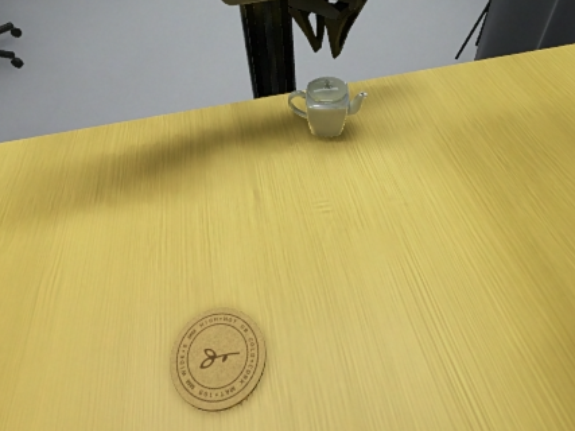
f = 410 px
Q1. The teapot lid at <331, 85> vs the brown cork coaster at <232, 368>, which is nearer the lens?
A1. the brown cork coaster

Q2. In this picture, how far from the camera is the surface at <205, 313>?
A2. 46.7 centimetres

Q3. Between the surface at <178, 391> and the surface at <269, 74>, which is nearer the lens?
A3. the surface at <178, 391>

Q4. How far back from the lens is the surface at <278, 30>?
A4. 80.3 centimetres

Q5. The surface at <286, 42>: more than 40 centimetres from the lens or not?
A5. yes

